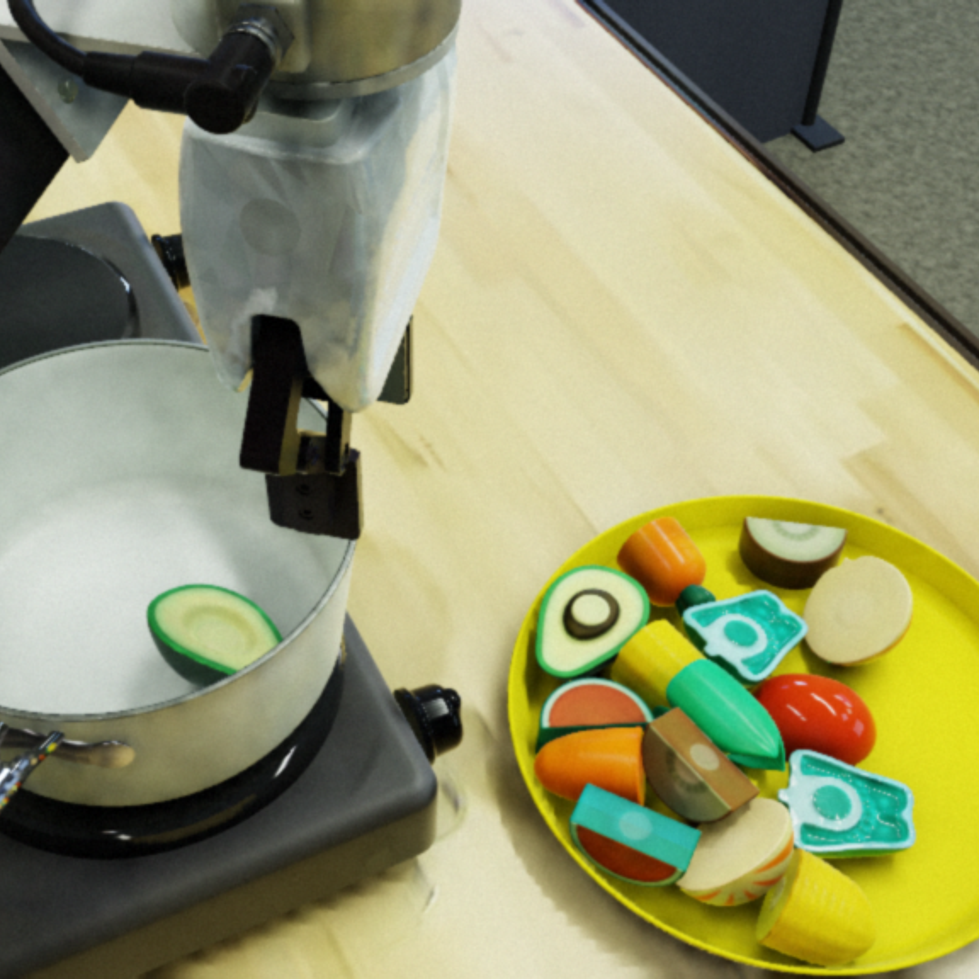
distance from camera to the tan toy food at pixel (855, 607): 68 cm
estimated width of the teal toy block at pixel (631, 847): 3 cm
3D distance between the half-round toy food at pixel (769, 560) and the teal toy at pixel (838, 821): 14 cm
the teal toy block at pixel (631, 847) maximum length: 5 cm
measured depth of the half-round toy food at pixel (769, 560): 71 cm
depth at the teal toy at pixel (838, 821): 62 cm
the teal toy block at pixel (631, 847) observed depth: 60 cm
